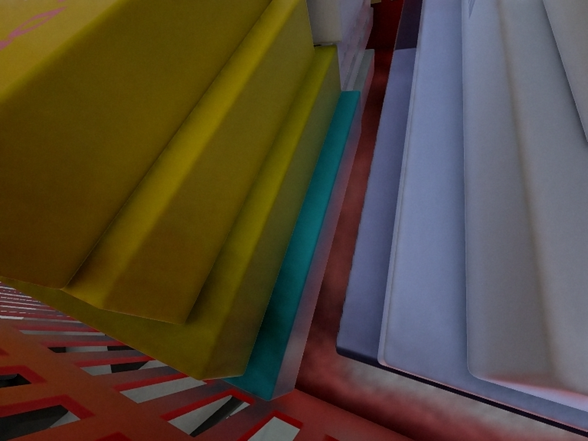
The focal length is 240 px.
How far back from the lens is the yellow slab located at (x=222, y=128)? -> 5.7 cm
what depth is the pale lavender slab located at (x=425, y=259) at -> 4.3 cm
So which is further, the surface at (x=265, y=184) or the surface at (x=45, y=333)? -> The surface at (x=45, y=333)
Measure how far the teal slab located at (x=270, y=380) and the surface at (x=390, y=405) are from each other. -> 5.6 cm
